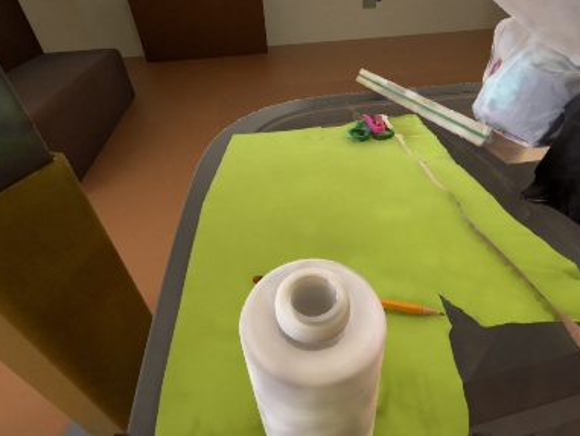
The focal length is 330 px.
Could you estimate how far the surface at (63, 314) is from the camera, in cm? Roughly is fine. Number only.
45
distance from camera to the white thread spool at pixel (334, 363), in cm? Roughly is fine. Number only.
10
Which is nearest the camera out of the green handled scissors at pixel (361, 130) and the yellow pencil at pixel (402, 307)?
yellow pencil
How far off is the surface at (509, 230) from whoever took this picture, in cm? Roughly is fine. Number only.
29
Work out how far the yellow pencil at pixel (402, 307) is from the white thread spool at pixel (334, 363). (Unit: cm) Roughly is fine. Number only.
15
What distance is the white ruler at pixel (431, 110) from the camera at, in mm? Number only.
498
